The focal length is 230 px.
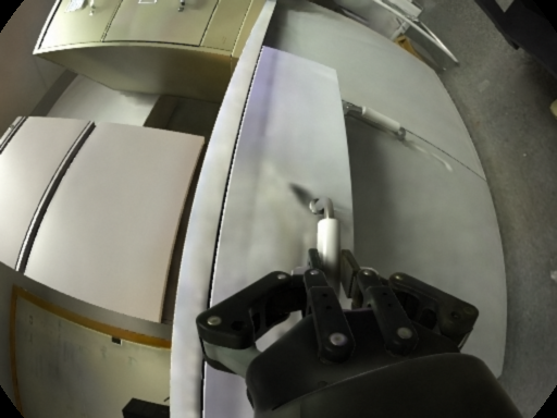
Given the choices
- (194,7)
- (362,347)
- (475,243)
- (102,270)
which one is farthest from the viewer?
(194,7)

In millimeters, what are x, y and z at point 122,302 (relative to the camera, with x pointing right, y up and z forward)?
(-229, -136, 259)

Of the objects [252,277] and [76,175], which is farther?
[76,175]

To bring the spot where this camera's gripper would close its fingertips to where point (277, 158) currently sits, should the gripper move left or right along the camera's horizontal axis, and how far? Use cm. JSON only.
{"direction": "left", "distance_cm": 3.8}

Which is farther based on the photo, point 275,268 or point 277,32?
point 277,32

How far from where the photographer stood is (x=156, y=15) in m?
0.390

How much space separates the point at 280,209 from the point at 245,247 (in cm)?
4.4

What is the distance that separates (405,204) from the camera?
0.323m

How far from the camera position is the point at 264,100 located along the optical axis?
0.232 meters

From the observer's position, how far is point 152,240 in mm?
322

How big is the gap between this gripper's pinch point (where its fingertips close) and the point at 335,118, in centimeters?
17.9

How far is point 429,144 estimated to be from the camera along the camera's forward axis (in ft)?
1.393

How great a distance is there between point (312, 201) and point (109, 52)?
0.743 metres

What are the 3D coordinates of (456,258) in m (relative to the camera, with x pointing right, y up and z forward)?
(0.335, -0.093, 0.329)

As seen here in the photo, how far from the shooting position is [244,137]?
0.676 feet

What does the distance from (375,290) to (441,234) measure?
34.2 cm

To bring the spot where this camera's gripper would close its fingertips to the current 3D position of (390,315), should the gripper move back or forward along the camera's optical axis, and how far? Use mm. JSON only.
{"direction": "back", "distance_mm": 92}

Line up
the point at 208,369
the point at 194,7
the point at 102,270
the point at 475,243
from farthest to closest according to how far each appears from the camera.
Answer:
the point at 194,7, the point at 475,243, the point at 102,270, the point at 208,369

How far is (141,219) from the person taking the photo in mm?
331

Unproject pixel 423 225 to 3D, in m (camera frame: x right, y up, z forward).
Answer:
(0.241, -0.028, 0.323)

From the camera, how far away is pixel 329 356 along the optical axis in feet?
0.201

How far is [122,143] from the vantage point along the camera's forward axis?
0.387 m

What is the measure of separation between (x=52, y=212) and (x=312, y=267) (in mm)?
454

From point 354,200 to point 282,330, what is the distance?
7.70 inches

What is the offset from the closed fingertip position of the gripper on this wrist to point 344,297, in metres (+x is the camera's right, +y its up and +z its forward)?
(0.019, -0.037, 0.013)

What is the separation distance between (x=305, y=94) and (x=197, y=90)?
0.830 metres
